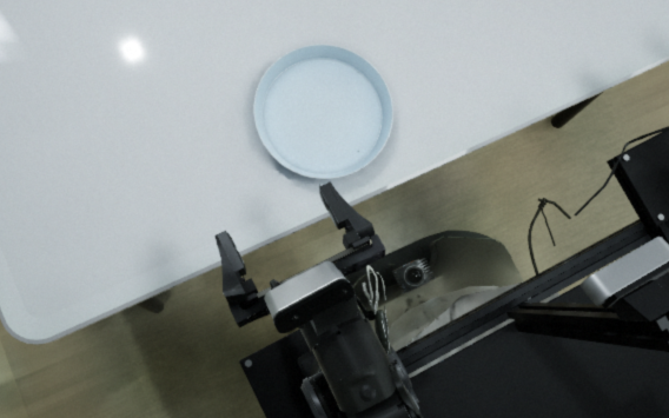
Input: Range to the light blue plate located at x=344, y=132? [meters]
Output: 0.716
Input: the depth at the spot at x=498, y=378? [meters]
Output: 0.748
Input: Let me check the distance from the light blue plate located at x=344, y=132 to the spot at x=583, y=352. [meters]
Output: 0.450
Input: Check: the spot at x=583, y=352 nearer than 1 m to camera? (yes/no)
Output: Yes.
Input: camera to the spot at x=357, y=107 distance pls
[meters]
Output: 0.724
